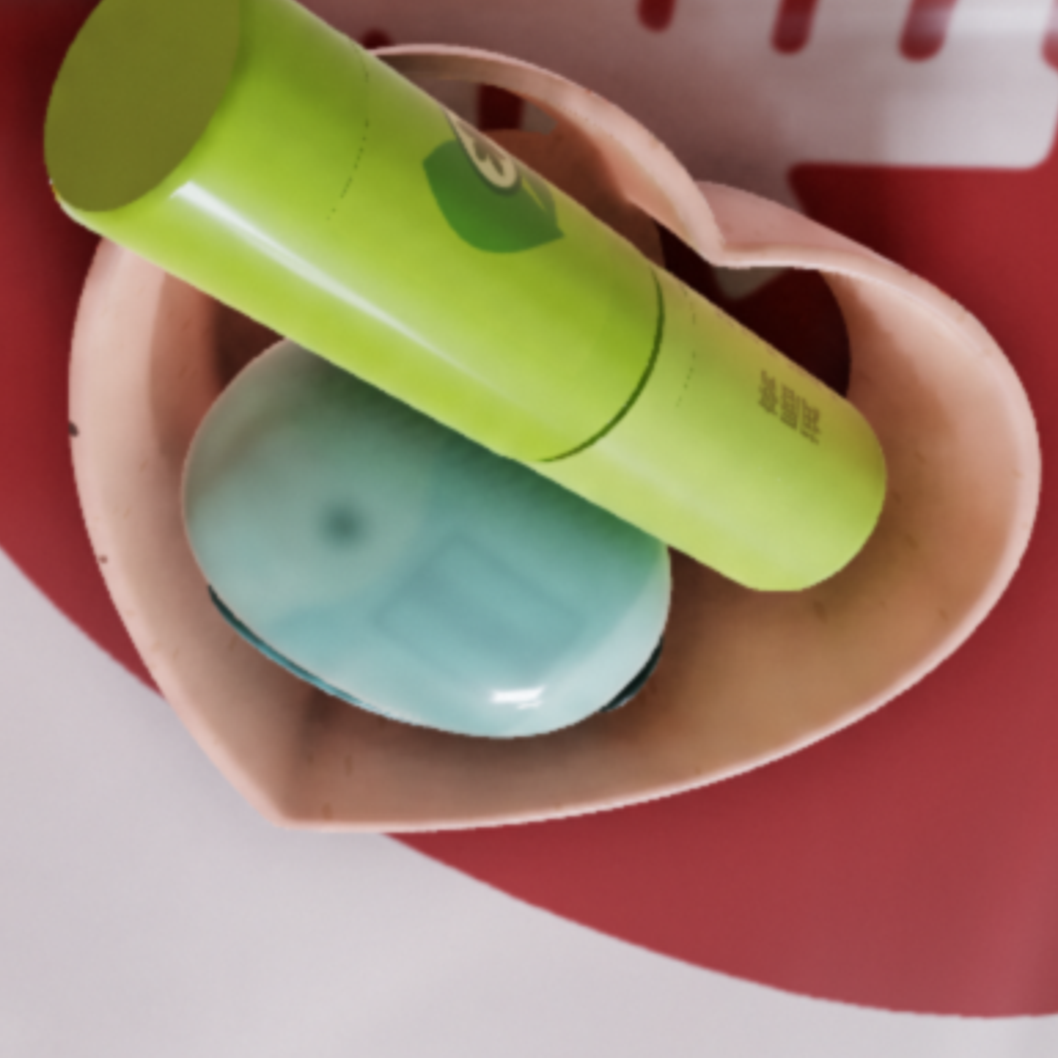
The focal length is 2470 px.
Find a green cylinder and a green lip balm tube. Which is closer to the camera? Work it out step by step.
Green cylinder: pixel (212, 103), depth ≈ 13.8 cm
Green lip balm tube: pixel (737, 507), depth ≈ 17.9 cm
Comparison: 13.8 < 17.9
Closer to the camera: green cylinder
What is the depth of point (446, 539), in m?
0.183
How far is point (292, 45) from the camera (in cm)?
14.1
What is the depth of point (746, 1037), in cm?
24.8
